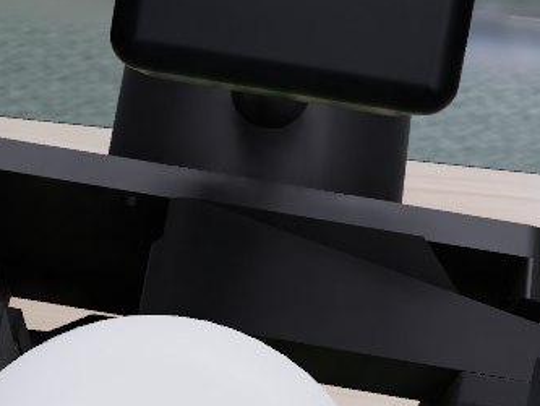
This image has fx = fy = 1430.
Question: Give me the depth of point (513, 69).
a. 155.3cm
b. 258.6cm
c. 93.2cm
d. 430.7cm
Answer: a.

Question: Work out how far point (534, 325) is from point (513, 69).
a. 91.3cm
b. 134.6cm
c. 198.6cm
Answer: b.

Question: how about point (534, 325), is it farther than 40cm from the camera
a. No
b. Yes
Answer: a.

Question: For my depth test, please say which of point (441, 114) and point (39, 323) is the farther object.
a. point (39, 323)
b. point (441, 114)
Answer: b.

